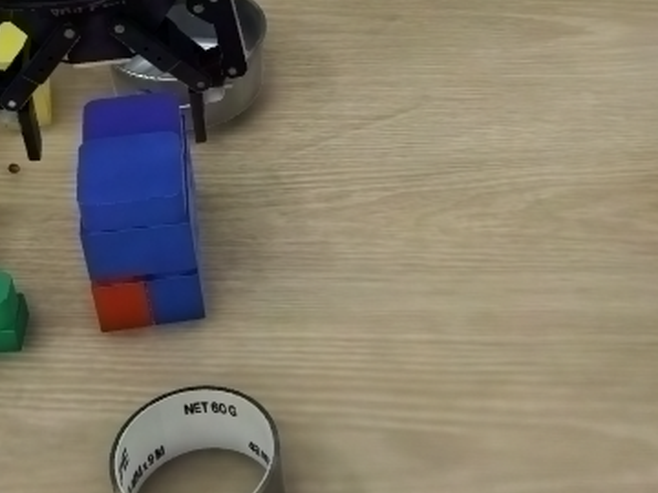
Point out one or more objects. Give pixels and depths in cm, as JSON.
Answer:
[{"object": "blue block", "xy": [132, 232], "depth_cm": 74.5}]

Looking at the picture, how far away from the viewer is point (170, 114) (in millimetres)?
814

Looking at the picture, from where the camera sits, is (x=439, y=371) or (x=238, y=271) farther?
(x=238, y=271)

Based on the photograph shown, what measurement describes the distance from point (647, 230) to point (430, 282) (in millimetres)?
148

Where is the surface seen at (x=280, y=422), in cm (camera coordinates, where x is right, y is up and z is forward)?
(-2.7, -9.8, 74.1)

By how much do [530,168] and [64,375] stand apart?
1.109 ft

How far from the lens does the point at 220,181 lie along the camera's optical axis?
89.3cm

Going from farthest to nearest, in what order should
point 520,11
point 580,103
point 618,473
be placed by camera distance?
point 520,11 > point 580,103 > point 618,473

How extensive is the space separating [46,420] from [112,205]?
12.9 centimetres

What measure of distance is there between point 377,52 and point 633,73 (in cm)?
19.4

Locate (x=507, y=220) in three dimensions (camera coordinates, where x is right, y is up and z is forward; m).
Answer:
(0.117, 0.017, 0.851)

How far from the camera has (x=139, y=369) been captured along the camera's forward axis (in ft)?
2.542

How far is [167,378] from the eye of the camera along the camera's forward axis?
0.769 metres

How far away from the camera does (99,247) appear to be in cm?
74.9

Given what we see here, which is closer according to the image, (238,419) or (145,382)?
(238,419)

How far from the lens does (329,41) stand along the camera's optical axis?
3.305ft

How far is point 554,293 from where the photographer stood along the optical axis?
80.2 centimetres

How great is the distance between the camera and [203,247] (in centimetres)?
84.7
